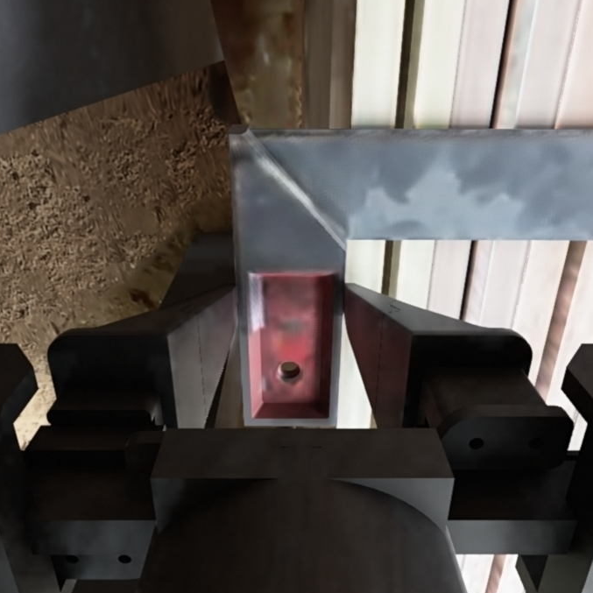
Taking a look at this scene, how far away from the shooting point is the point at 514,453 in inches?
3.98

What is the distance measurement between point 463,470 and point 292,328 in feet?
0.307

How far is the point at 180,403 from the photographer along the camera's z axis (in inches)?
4.82

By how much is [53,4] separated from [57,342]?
17.9 centimetres

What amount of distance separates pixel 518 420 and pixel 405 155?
0.304 feet

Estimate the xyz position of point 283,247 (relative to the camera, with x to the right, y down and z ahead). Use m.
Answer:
(-0.005, -0.020, 0.165)

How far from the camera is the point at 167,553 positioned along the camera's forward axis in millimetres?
79

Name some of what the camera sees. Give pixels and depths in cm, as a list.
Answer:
- try square (560,193): 16.1 cm

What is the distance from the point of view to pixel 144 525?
100 millimetres

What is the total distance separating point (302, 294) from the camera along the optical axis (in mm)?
182

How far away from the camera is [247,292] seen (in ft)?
0.578

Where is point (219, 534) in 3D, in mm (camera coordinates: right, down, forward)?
(-11, 33, 74)

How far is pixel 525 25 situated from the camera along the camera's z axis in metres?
0.137

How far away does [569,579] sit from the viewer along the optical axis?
4.15 inches

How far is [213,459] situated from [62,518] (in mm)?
40
